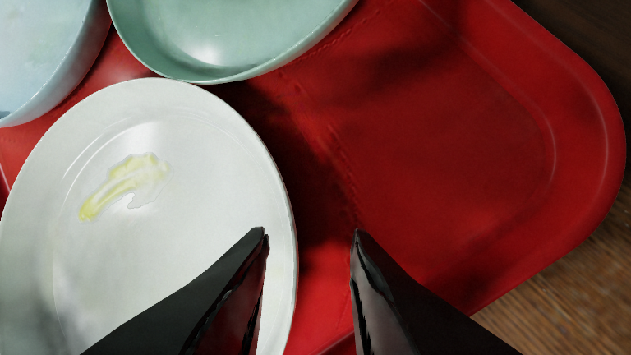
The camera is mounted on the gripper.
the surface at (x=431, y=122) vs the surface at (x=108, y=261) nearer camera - The surface at (x=431, y=122).
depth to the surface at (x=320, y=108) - 14.5 centimetres.
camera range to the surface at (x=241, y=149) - 15.0 centimetres.
